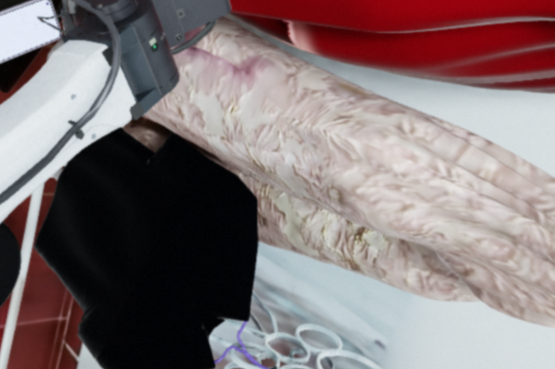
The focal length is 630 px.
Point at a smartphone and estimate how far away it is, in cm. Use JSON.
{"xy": [2, 39], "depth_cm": 103.5}
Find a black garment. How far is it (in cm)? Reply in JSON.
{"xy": [172, 262], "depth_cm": 93.3}
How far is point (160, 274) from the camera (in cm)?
94.9
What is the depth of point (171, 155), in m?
0.942
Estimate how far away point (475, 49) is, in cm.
58.3
